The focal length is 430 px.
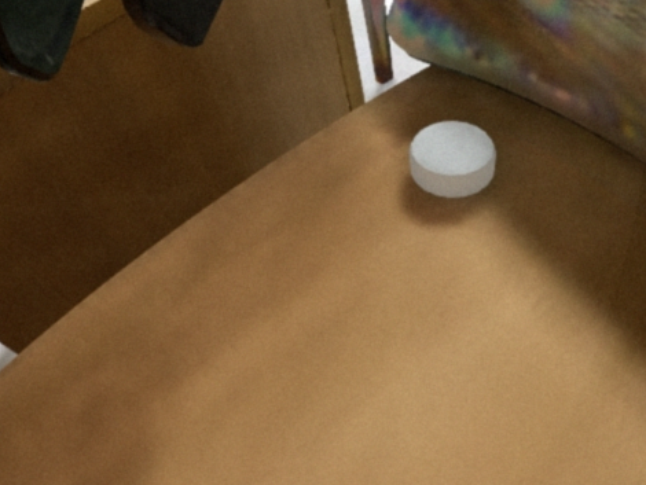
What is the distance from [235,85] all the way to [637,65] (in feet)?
0.899

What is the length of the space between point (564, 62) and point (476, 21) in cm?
2.4

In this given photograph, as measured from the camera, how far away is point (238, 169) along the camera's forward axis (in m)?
0.341

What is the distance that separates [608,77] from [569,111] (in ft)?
0.049

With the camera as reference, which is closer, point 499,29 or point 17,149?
point 499,29

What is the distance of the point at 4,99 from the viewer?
0.657 ft

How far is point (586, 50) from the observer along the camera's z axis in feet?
0.227

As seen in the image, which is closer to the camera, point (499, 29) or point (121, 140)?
point (499, 29)

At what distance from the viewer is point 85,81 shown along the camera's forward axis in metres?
0.227

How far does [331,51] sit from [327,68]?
0.047ft

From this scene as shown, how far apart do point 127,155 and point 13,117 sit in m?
0.087

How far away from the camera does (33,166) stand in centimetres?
23.7

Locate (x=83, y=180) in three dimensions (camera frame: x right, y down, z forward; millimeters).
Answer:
(-167, -42, 266)

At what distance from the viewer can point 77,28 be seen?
0.203 metres

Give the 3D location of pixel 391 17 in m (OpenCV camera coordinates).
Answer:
(0.018, -0.062, 0.107)

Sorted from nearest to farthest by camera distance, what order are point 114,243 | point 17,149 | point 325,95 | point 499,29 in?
point 499,29 → point 17,149 → point 114,243 → point 325,95

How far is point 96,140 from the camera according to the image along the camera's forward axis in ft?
0.838

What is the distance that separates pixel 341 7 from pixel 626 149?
0.913 feet

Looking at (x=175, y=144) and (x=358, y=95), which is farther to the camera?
(x=358, y=95)

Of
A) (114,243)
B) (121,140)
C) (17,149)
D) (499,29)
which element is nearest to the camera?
(499,29)

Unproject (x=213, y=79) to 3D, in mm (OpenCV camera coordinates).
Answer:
(-77, -113, 279)

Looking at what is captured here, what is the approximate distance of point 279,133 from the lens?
0.343 metres

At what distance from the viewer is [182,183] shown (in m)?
0.317
